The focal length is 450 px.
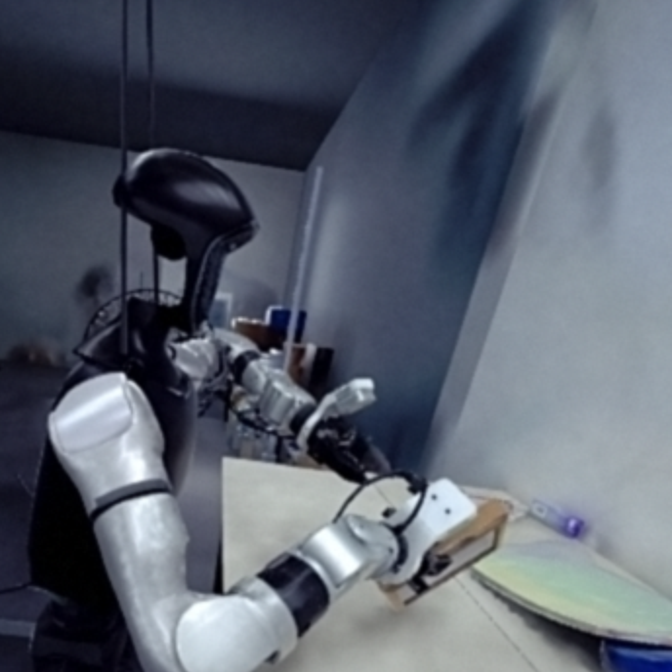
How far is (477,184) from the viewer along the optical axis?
6.898 feet

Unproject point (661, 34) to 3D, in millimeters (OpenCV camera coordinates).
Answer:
(610, -537, 1467)

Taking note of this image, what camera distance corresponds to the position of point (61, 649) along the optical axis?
0.40m

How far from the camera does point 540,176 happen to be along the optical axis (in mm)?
1733

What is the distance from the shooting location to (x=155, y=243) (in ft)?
1.52

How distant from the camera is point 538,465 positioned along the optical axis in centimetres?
130.2

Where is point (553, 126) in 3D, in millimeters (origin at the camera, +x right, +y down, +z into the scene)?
(520, -475, 1751)

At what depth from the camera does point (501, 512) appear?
0.55m

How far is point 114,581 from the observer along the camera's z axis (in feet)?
0.81

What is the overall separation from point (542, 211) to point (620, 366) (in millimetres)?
604

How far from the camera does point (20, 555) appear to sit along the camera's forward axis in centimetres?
149.6

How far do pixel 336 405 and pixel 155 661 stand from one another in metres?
0.41

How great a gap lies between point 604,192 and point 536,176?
1.074 ft
